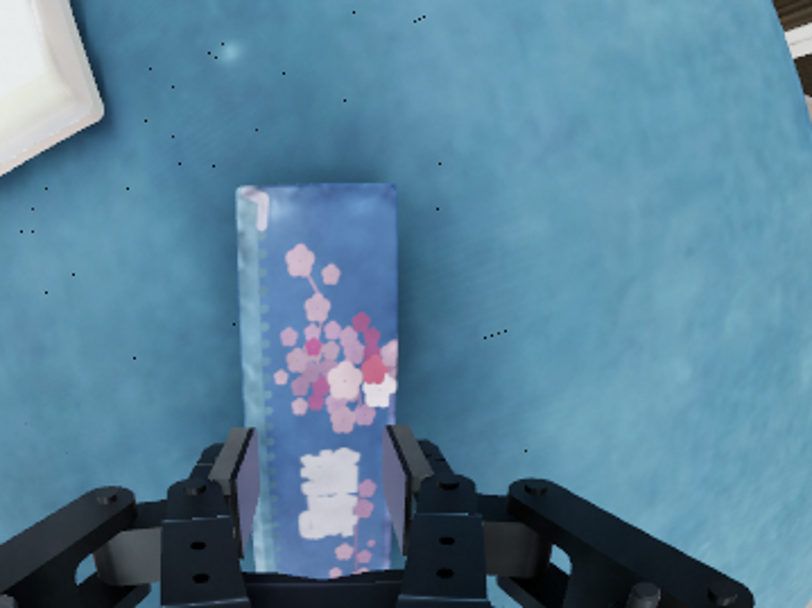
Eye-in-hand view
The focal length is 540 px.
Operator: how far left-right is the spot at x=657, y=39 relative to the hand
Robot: The left-right offset of the spot at x=657, y=39 with respect to the end effector is 15.1 centimetres to the right.
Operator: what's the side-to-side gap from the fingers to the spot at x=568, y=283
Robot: The left/right displacement of the spot at x=568, y=283 relative to the tool tip is 10.1 centimetres to the right.
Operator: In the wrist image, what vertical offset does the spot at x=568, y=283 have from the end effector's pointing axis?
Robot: In the end effector frame, the vertical misalignment between the approach axis and the spot at x=568, y=283 is 4.6 centimetres up.
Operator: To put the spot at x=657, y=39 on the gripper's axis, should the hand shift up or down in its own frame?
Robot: To aim directly at the spot at x=657, y=39, the end effector must shift, in its own frame, up.
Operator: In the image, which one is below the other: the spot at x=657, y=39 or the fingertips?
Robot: The fingertips appear below the spot at x=657, y=39 in the image.
